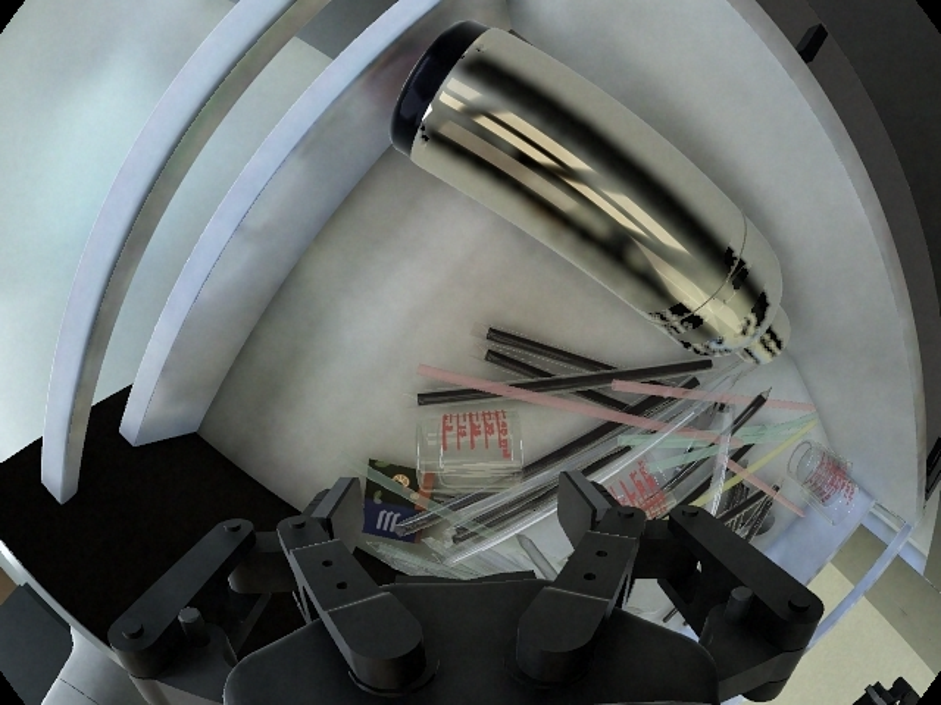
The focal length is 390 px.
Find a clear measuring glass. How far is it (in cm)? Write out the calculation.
Location: (471, 467)
Edge pixels: (414, 450), (523, 450)
Size in pixels = 523 − 414 = 109 px
Actual size ≈ 5.2 cm
Depth = focal length × actual size ÷ size in pixels = 390 × 5.2 ÷ 109 = 18.6 cm
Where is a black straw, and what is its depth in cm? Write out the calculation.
Location: (522, 370)
Edge pixels: (470, 348), (544, 377)
Size in pixels = √((544 − 470)² + (377 − 348)²) = 79 px
Actual size ≈ 4.3 cm
Depth = focal length × actual size ÷ size in pixels = 390 × 4.3 ÷ 79 = 21.2 cm
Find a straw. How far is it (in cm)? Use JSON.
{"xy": [593, 454], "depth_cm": 21.2}
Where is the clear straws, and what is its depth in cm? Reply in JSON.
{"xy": [716, 481], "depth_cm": 20.7}
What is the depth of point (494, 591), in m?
0.070
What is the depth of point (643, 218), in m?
0.126
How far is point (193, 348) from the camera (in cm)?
16.2
